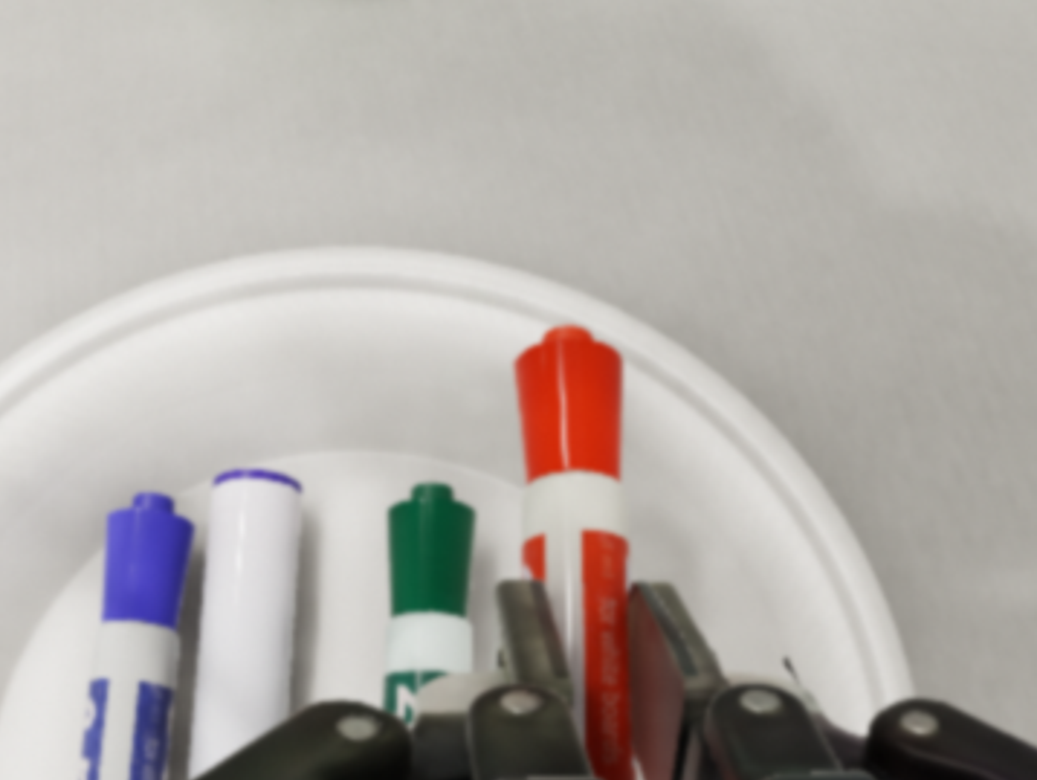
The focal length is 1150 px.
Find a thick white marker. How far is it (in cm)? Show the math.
Pixel: (256, 668)
Edges: (200, 622), (291, 629)
Apparent size = sqrt((291 - 200)^2 + (629 - 622)^2) = 91 px
Physical size: about 1.8 cm
Depth = focal length * physical size / apparent size = 1150 * 1.8 / 91 = 22.7 cm
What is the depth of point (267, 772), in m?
0.11
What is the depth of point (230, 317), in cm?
23.6
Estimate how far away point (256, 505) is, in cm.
22.8
